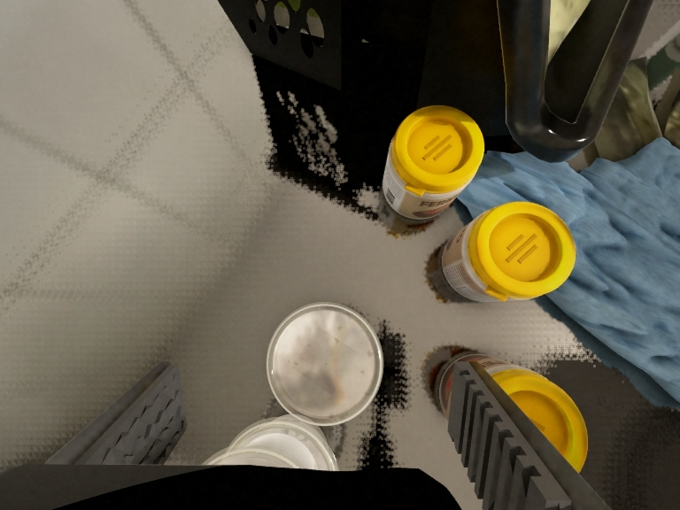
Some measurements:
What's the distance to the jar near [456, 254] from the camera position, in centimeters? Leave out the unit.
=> 18.3
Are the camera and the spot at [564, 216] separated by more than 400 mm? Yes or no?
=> no
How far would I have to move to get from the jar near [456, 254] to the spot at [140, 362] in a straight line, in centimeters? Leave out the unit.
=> 24.3
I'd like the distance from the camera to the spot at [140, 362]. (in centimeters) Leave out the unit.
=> 21.8
